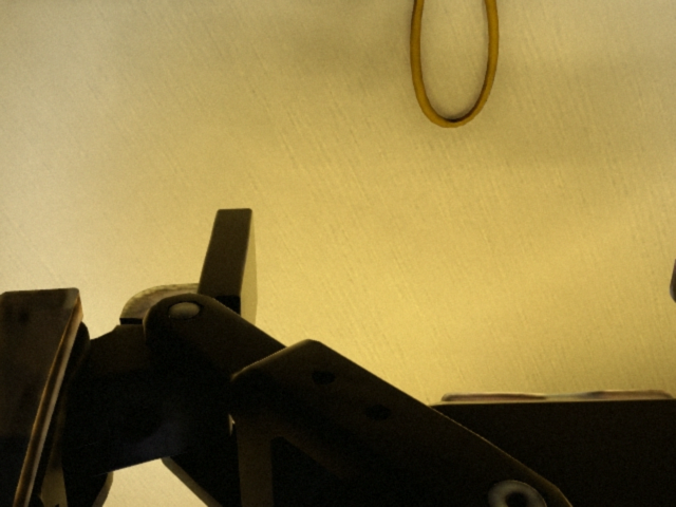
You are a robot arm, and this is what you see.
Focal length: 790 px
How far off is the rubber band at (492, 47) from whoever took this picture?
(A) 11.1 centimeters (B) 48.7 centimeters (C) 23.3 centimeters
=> (C)
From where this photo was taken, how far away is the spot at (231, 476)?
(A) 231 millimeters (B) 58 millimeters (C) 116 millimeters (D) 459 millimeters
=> (C)
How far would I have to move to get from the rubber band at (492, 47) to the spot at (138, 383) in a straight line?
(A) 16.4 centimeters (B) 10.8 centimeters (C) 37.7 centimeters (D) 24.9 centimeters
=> (A)
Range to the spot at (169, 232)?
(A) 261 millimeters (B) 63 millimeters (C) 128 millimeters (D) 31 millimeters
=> (A)
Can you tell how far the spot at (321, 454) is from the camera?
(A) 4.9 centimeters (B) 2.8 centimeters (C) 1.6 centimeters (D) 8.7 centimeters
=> (D)
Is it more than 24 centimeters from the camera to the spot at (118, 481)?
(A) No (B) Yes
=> (B)
